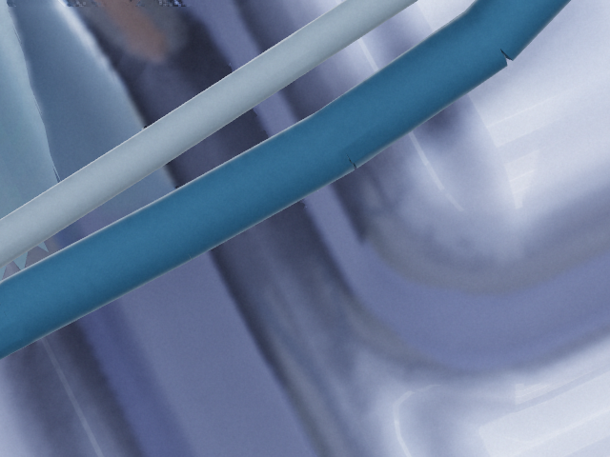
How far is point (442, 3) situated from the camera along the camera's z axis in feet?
1.934

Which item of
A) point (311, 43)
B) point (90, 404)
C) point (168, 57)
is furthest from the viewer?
point (90, 404)

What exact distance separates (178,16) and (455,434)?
12.6cm

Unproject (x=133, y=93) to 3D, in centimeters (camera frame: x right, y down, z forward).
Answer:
(-4.1, -3.3, 68.8)

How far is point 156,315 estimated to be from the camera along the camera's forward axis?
0.843 m

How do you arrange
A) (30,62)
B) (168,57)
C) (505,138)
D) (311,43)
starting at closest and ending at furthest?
1. (311,43)
2. (505,138)
3. (168,57)
4. (30,62)

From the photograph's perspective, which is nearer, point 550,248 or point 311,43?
point 311,43

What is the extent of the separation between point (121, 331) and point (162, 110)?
0.268m

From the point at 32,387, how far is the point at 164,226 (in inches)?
16.06

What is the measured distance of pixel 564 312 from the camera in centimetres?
62.2

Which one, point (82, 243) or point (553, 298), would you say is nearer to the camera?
point (82, 243)

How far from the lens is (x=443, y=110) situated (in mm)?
582

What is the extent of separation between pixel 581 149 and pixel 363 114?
0.049 metres

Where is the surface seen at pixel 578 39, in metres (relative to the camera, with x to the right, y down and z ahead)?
(0.056, -0.039, 0.587)

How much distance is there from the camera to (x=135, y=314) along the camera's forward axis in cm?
89.8

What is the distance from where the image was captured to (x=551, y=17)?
56.7cm

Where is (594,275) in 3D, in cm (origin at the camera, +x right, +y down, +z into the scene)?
(6.2, 1.0, 60.7)

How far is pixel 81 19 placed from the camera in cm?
72.2

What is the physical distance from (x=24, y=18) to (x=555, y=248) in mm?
287

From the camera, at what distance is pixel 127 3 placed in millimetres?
709

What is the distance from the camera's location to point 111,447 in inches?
37.33

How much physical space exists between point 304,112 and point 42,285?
3.03 inches
